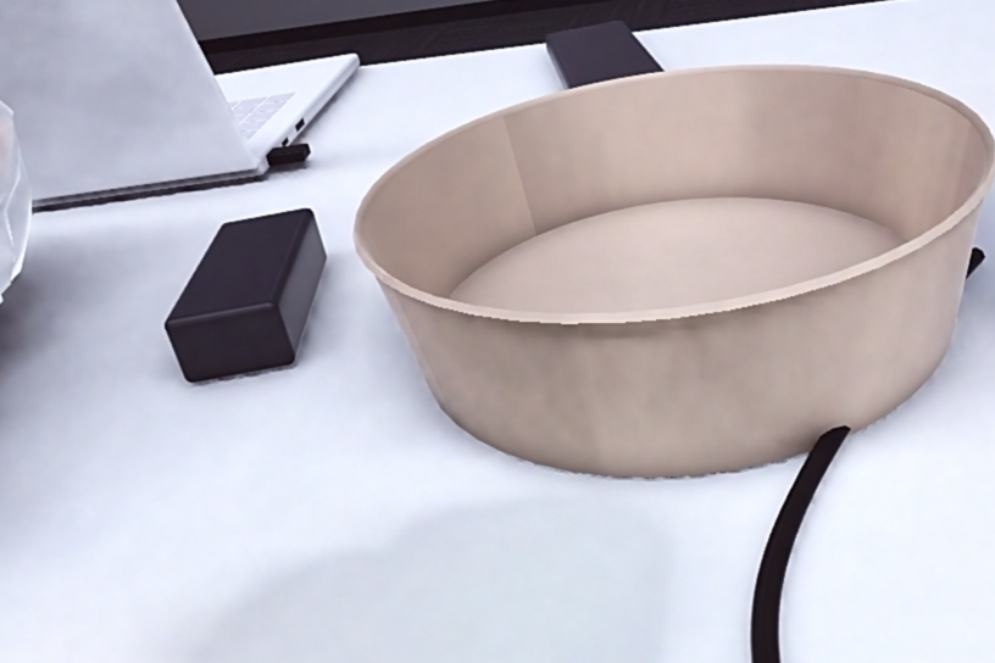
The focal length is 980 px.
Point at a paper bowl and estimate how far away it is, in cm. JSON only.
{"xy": [739, 330], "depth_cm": 21.5}
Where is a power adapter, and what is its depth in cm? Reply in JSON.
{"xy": [268, 267], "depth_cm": 34.0}
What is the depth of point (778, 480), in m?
0.23
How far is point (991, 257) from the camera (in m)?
0.31
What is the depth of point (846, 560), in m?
0.21
